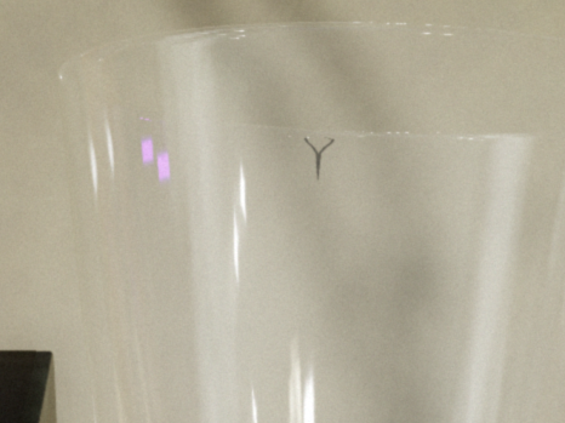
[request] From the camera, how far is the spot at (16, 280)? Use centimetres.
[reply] Approximately 18 centimetres.
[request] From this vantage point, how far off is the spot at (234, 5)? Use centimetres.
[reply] Approximately 20 centimetres.
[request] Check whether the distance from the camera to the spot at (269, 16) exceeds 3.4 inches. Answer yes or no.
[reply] Yes.
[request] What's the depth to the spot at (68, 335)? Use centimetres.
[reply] Approximately 18 centimetres.
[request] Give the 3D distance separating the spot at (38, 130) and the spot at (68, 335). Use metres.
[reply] Approximately 0.03 metres.
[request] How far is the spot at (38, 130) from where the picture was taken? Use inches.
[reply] Approximately 7 inches.
